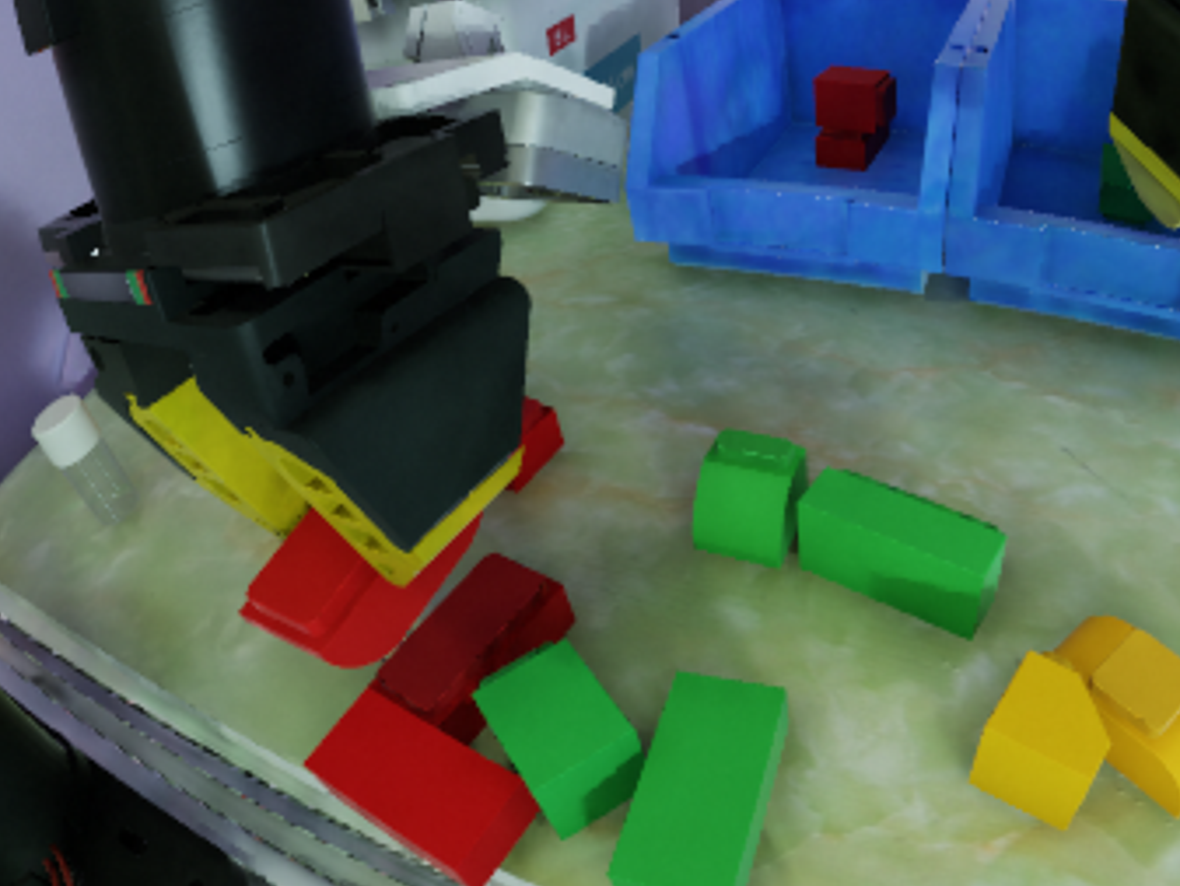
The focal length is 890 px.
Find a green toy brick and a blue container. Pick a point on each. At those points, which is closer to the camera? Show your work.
Green toy brick: at (688, 831), depth ≈ 21.9 cm
Blue container: at (740, 99), depth ≈ 47.1 cm
Depths: 21.9 < 47.1
Closer: green toy brick
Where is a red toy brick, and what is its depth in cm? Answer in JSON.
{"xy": [418, 779], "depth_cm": 23.6}
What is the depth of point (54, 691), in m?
0.327
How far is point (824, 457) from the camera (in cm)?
33.9
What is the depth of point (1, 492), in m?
0.407
